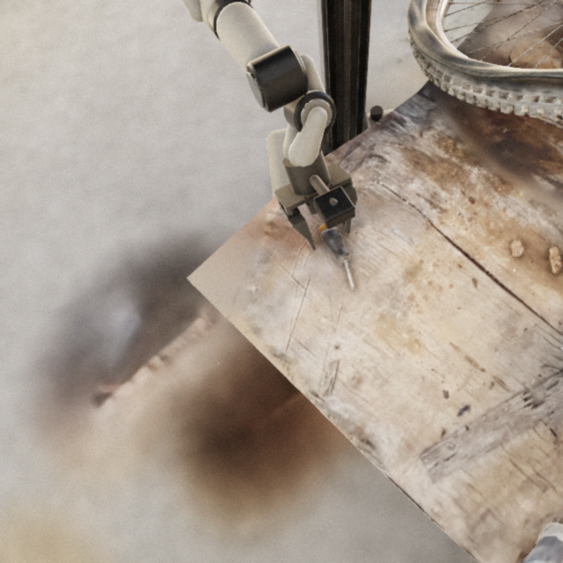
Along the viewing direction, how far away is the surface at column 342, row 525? 4.2 feet
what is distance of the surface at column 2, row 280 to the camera 5.6 feet
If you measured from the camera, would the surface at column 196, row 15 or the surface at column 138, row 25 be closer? the surface at column 196, row 15
